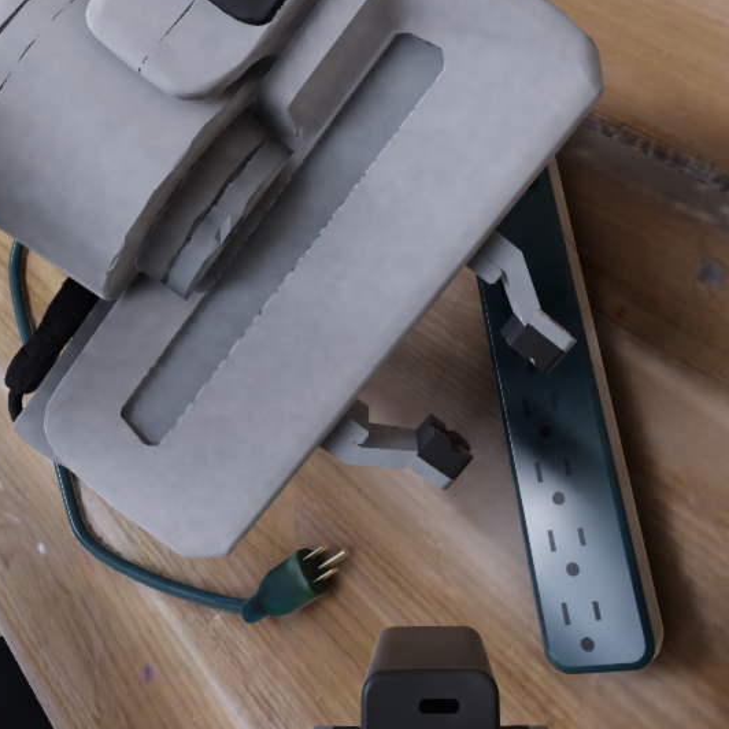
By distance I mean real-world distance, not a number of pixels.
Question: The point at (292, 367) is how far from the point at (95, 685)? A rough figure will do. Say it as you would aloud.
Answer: Thirty-four centimetres

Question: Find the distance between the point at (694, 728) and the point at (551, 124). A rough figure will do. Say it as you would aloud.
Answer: Twenty-five centimetres

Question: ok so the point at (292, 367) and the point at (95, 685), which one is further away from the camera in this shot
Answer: The point at (95, 685)

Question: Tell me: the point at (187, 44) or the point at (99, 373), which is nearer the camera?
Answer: The point at (187, 44)

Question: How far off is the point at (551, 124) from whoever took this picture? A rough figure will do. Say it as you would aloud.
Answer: Eighteen centimetres

